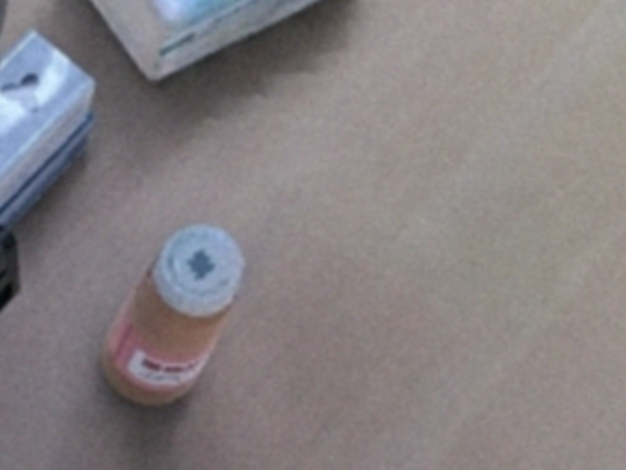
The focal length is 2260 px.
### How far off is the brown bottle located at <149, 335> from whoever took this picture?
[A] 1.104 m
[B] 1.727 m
[A] 1.104 m

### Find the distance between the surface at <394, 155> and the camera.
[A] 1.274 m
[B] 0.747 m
[A] 1.274 m

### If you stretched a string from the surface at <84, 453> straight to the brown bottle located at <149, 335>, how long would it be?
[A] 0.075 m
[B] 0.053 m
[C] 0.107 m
[C] 0.107 m

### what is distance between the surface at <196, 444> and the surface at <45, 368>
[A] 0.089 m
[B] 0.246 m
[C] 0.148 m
[A] 0.089 m

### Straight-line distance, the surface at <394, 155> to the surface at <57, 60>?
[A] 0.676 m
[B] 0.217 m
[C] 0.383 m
[B] 0.217 m

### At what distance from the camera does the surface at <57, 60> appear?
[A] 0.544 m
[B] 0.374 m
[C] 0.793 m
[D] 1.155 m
[D] 1.155 m

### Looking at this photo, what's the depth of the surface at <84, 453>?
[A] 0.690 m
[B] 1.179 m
[B] 1.179 m

